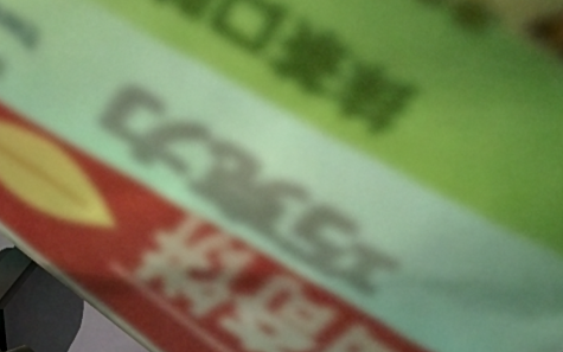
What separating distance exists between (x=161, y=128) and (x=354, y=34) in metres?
0.03

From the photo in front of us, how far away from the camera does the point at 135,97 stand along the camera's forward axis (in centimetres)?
10.0

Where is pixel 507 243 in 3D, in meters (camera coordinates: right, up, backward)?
(0.030, -0.009, -0.099)

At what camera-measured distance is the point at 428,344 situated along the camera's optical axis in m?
0.11

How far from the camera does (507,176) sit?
94 mm

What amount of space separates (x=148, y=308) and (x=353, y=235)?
38mm

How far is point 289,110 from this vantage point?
0.314 ft

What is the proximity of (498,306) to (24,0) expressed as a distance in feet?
0.25

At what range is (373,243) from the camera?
10.4 centimetres

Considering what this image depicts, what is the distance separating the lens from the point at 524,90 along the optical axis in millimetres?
87

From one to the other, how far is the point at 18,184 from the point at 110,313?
26mm

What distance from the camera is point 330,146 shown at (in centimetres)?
9.7

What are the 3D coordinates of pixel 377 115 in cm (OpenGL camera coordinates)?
(1.2, 0.8, -9.3)

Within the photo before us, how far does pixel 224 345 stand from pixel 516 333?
0.04m

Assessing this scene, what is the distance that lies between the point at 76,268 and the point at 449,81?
67 millimetres

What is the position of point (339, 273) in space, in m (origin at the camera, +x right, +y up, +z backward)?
(0.008, -0.014, -0.108)

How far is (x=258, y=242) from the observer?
0.11 m

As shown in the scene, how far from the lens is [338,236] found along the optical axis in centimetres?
10.5
